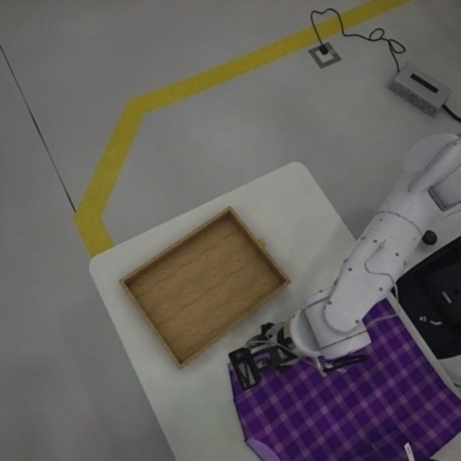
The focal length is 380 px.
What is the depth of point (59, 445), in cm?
130.9
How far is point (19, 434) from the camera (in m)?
1.31
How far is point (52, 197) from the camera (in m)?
1.58
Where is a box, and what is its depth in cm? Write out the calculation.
Position in the image: (217, 258)
Endpoints: (149, 325), (263, 247)
Size in pixels = sqrt((263 - 149)^2 + (325 - 247)^2) = 138 px
Actual size: about 30.7 cm
Depth = focal length * actual size / size in pixels = 380 * 30.7 / 138 = 84.5 cm
